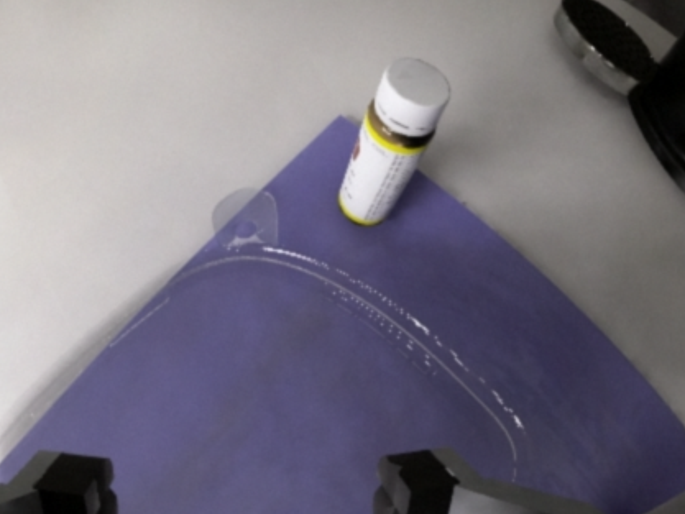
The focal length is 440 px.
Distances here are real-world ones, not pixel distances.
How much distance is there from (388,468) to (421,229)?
5.24 inches

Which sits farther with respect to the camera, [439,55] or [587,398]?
[439,55]

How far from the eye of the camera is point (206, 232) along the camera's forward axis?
17.8 cm

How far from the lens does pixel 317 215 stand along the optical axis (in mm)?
188

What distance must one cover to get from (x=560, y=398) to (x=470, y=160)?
0.410ft

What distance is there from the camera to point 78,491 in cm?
5.3

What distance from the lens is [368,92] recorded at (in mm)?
225

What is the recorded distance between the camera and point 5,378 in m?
0.14

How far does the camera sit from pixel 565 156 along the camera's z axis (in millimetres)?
238

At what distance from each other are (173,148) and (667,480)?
0.32 m

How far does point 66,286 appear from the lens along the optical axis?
0.16m

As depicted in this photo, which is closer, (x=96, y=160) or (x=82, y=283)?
(x=82, y=283)

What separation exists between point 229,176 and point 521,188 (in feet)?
0.49

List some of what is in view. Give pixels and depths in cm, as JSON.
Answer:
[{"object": "white bottle", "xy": [363, 202], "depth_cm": 17.1}]

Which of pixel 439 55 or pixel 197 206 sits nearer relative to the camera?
pixel 197 206

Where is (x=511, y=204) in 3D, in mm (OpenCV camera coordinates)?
(88, -26, 215)

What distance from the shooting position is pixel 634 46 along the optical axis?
256 mm

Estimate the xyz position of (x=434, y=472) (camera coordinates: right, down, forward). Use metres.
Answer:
(0.018, 0.038, 0.072)
